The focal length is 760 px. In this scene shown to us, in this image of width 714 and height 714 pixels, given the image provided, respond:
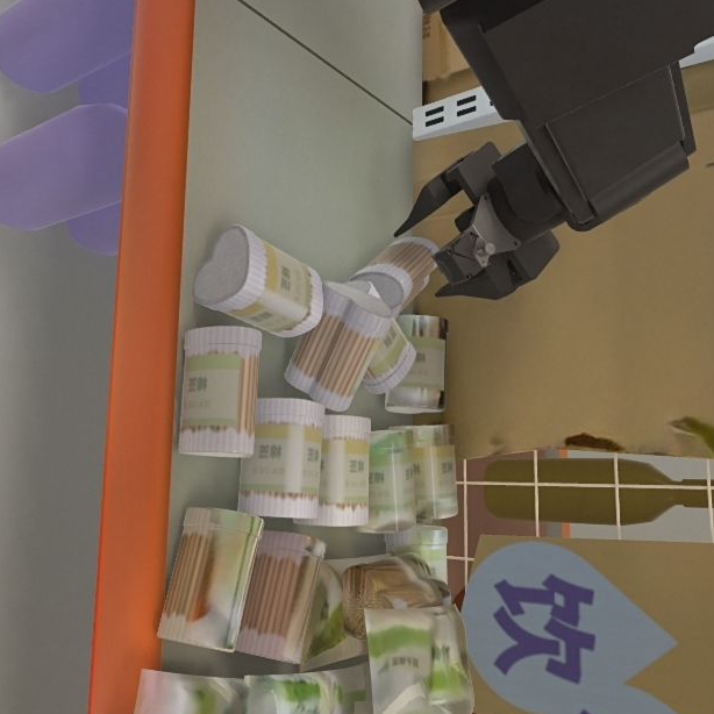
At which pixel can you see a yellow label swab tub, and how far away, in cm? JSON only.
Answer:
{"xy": [286, 295], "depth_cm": 48.5}

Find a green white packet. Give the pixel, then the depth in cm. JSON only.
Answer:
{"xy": [437, 695], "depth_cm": 48.7}

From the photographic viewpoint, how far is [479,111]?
0.69m

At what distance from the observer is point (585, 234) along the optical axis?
0.63 metres

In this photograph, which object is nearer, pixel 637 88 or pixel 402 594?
pixel 637 88

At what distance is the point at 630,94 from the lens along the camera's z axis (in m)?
0.38

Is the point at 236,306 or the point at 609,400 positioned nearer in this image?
the point at 236,306

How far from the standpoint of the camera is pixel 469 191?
558 millimetres

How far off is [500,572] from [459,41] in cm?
43.9

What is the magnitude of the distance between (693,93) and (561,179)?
247 mm

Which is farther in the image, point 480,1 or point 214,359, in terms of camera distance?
point 214,359

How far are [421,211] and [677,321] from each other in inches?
8.22

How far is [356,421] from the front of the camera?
530 millimetres

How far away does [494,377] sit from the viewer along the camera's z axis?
2.126 feet

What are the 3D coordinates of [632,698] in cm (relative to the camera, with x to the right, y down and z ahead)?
(19.7, 24.5, 55.8)

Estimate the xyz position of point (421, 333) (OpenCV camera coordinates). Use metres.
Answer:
(0.053, -0.020, 0.628)

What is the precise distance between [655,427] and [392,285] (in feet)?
0.73

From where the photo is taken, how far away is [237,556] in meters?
0.43

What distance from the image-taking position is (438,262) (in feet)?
1.72
